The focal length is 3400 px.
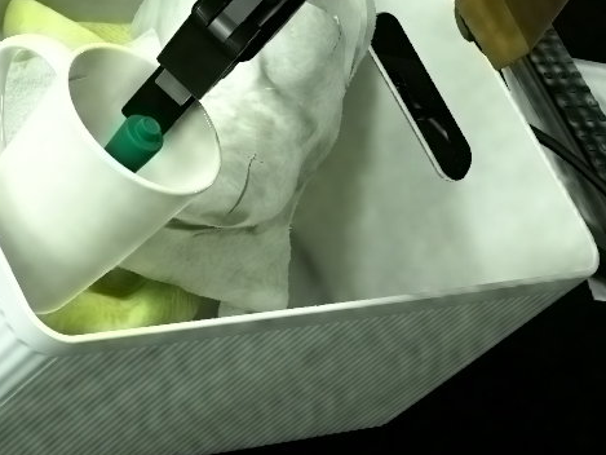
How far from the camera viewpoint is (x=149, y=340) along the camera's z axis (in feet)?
4.855

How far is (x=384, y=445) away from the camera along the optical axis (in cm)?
178.5

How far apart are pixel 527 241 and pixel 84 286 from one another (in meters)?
0.309

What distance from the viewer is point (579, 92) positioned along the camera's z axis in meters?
2.056

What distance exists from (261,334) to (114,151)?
0.475 ft

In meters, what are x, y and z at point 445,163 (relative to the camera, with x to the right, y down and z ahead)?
(0.082, -0.037, 1.963)

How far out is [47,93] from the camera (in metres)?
1.466

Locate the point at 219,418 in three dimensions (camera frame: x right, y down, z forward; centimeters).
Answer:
(-4.0, 9.2, 163.6)

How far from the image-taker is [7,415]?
1.497m

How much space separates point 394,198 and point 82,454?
271 millimetres

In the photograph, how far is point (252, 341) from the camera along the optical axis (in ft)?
5.082

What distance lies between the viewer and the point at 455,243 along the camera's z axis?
1.761 metres

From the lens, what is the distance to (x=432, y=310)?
1625 mm

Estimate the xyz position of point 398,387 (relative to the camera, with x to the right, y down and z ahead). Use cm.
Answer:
(4.8, 8.1, 172.5)

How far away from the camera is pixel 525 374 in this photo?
6.209 ft
